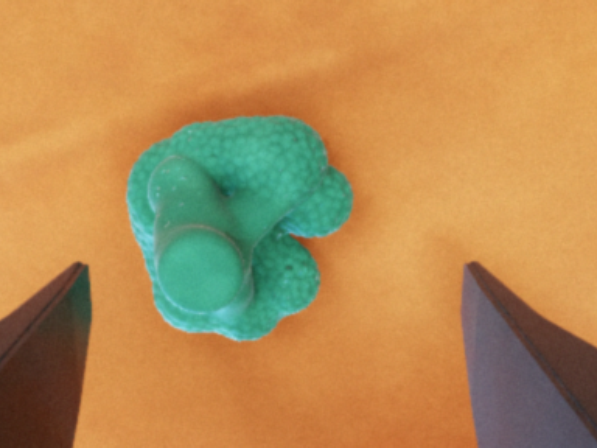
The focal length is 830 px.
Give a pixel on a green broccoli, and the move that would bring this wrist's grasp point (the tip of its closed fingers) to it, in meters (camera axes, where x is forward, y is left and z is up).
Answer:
[237, 207], offset (0.003, 0.008, 0.017)

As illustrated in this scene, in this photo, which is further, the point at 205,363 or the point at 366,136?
the point at 205,363

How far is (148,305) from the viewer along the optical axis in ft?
0.715

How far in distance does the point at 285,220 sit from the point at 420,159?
0.132 ft

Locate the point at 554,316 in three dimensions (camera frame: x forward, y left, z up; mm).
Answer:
(228, -70, -25)

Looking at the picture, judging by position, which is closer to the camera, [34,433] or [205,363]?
[34,433]

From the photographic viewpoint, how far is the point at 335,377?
0.235 metres

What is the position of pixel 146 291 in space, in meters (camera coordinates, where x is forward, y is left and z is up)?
(0.216, 0.039, -0.018)

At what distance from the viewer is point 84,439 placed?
0.241m

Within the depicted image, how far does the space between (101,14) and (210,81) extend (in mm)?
27

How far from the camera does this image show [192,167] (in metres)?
0.172

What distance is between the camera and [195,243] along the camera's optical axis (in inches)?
5.91

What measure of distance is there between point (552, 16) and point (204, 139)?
0.081m

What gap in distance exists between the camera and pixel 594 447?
10.3cm

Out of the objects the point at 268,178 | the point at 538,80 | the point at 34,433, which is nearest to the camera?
the point at 34,433

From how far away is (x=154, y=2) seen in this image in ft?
0.584

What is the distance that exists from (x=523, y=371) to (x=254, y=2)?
0.320 feet

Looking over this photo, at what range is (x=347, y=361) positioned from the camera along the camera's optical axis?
9.13 inches
